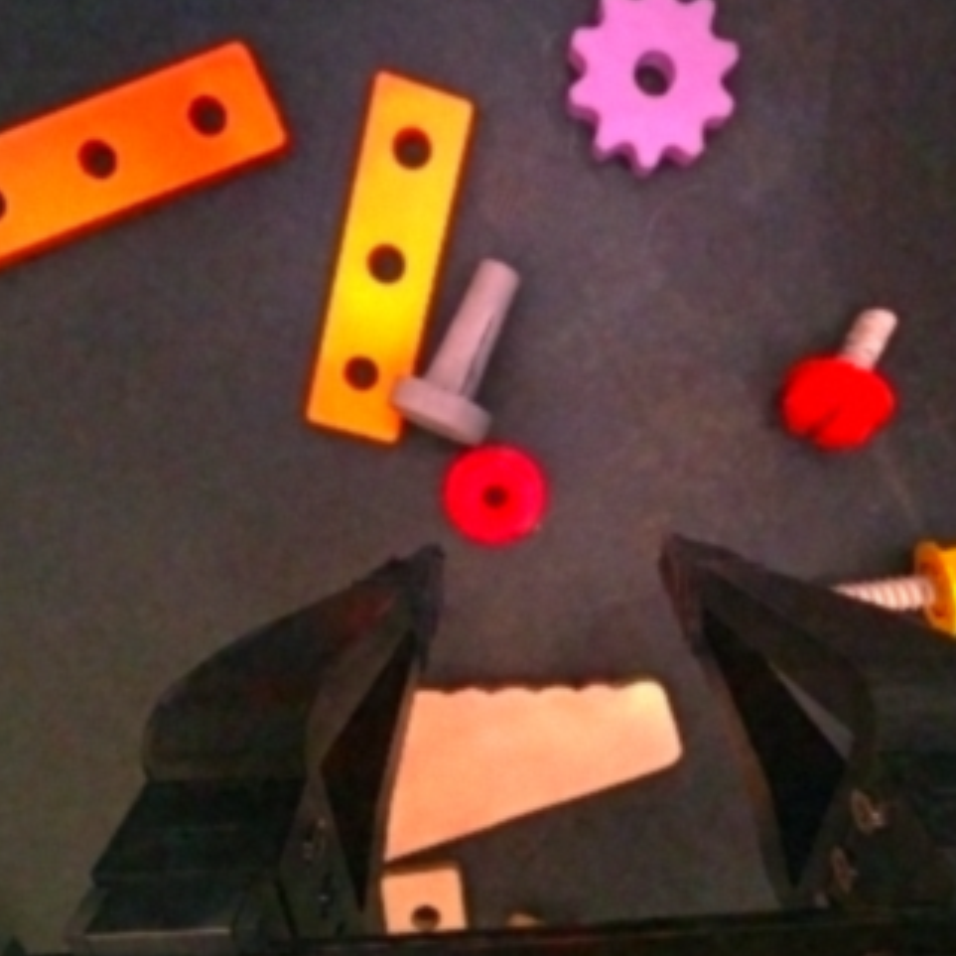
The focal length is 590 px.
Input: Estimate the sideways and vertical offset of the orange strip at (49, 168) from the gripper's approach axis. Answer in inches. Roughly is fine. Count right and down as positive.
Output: (-6, -3)
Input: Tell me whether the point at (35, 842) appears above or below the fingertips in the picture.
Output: below
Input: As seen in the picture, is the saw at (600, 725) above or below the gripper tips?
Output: below
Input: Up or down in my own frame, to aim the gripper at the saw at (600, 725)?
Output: down
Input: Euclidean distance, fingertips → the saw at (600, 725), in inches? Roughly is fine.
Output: 4
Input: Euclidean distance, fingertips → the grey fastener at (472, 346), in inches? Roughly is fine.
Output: 3
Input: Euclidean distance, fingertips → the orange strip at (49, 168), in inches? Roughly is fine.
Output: 8
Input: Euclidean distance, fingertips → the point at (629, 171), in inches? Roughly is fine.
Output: 5
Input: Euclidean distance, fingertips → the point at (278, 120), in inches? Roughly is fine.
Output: 6
